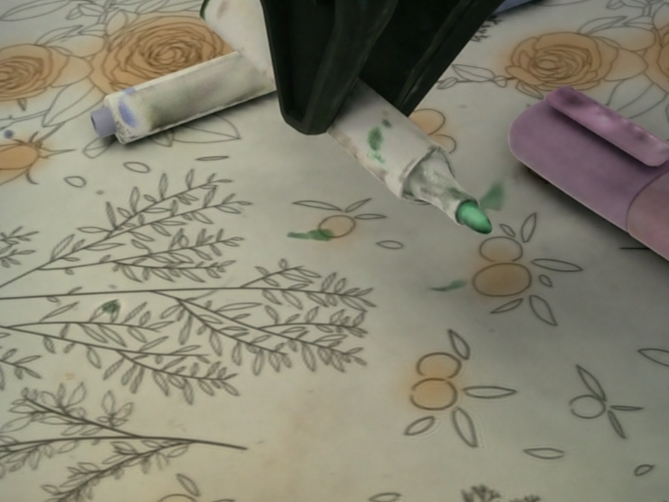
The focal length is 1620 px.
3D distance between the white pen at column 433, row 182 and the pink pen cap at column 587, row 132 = 3.2 inches.
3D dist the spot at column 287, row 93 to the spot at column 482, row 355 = 2.7 inches.
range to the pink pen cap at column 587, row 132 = 14.6 inches.
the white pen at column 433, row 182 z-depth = 11.8 inches.
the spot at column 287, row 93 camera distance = 12.9 inches.
